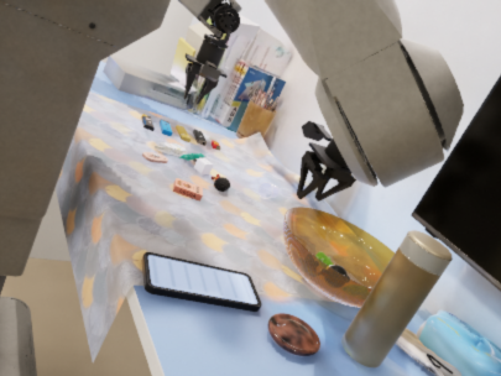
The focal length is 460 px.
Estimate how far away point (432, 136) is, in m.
0.347
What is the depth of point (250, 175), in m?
1.183
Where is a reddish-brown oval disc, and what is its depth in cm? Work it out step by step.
Pixel: (299, 333)
Edge pixels: (274, 315), (313, 354)
Size in the image = √((313 - 274)² + (354 - 315)²) = 55 px
True size ≈ 7.7 cm
Depth = focal length · true size / size in the image = 460 · 7.7 / 55 = 64.4 cm
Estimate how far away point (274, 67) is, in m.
1.512
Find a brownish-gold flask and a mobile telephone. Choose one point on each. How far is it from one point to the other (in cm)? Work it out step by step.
Brownish-gold flask: at (381, 320), depth ≈ 64.5 cm
Mobile telephone: at (178, 276), depth ≈ 62.0 cm
Difference across the image ≈ 28.2 cm
Depth difference = 64.5 - 62.0 = 2.5 cm
Total distance = √(difference across the image² + depth difference²) = √(28.2² + 2.5²) = 28.3 cm
